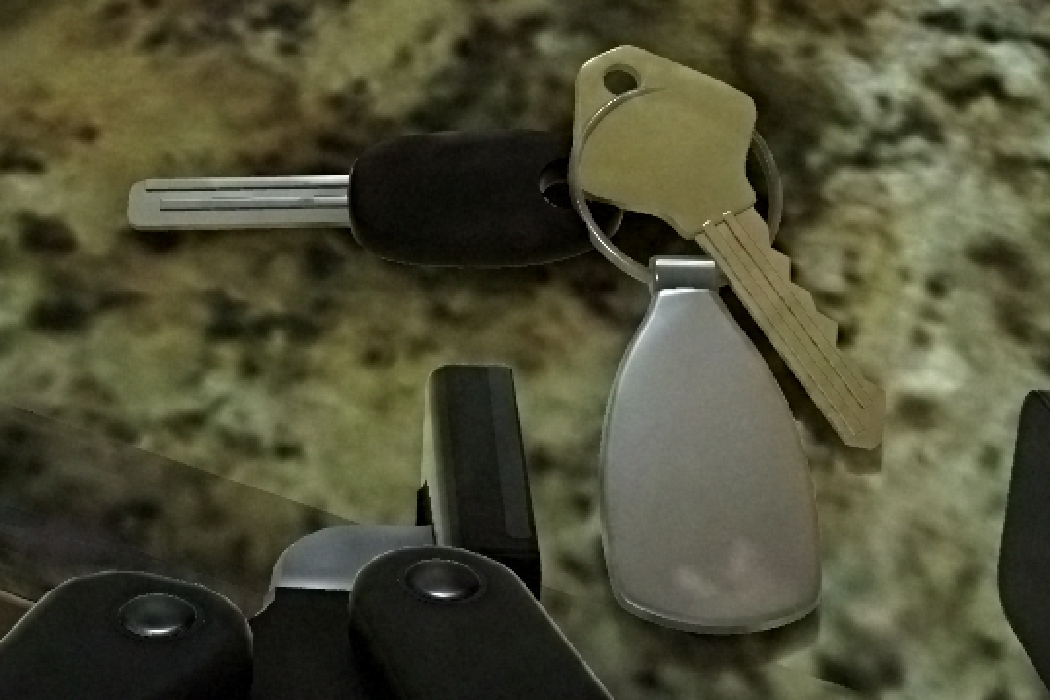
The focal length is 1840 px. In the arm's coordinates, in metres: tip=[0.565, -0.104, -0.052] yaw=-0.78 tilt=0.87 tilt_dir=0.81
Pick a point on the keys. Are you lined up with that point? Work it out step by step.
Keys: pixel (706, 443)
Going straight down, the gripper lands at: (694, 608)
Offset right in the picture ≈ 0.002 m
Offset up in the picture ≈ 0.019 m
Picture right, in the arm's axes = (cos(yaw), sin(yaw)) = (cos(-0.78), sin(-0.78)) = (0.711, -0.703)
Picture up, in the arm's axes = (-sin(yaw), cos(yaw)) = (0.703, 0.711)
Move = offset right * picture right + offset up * picture up = 0.002 * (0.711, -0.703) + 0.019 * (0.703, 0.711) = (0.015, 0.012) m
Goal = tip + move = (0.565, -0.104) + (0.015, 0.012) = (0.580, -0.092) m
Distance to move = sqrt(0.015^2 + 0.012^2) = 0.019 m
Lined up (within 0.02 m)? 0.019 < 0.02, so yes
